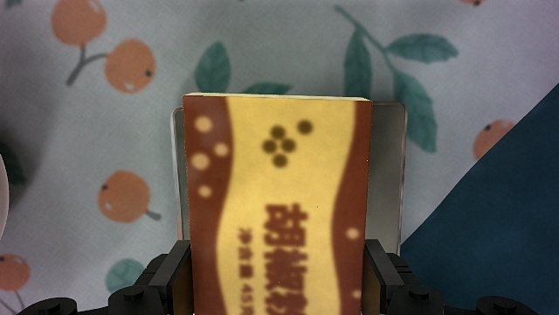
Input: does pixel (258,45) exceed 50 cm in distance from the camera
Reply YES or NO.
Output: NO
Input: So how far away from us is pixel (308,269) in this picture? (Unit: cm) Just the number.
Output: 14.0
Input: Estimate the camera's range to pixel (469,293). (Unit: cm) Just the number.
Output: 22.3
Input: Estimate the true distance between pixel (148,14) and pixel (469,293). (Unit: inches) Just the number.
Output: 8.2
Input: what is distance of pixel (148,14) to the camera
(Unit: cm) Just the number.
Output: 18.8
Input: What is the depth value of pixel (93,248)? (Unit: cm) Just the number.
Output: 21.2
